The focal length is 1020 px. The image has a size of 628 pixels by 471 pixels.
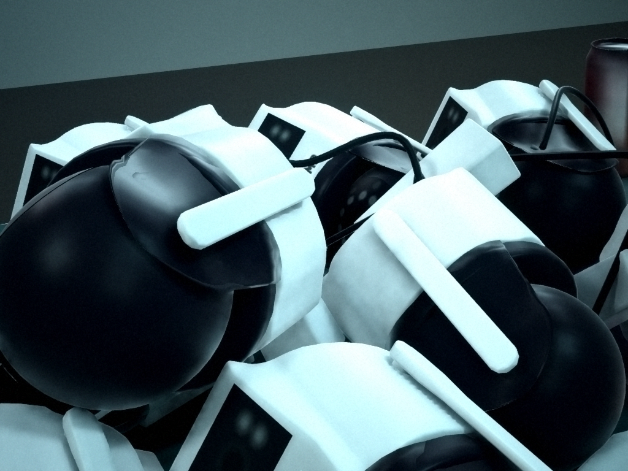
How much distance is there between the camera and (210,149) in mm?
430

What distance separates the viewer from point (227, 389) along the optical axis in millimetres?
399

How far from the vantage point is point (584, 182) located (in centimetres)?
64.6

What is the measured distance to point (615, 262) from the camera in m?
0.56

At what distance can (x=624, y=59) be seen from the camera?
0.84m

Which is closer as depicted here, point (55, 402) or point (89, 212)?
point (89, 212)

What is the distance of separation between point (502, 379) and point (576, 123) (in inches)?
10.88

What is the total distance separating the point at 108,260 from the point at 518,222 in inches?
9.80

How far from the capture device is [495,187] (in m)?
0.61

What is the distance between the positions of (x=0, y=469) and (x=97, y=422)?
0.04m

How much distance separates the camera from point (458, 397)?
1.291 ft

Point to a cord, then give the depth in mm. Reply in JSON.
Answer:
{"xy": [600, 156], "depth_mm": 575}

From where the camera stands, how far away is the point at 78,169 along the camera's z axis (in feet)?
1.42

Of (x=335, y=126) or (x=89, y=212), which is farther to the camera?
(x=335, y=126)

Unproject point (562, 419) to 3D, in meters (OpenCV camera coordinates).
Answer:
(0.113, 0.084, 0.462)

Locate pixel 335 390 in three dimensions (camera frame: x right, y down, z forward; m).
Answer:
(0.008, 0.060, 0.389)

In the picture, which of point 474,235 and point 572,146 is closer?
point 474,235
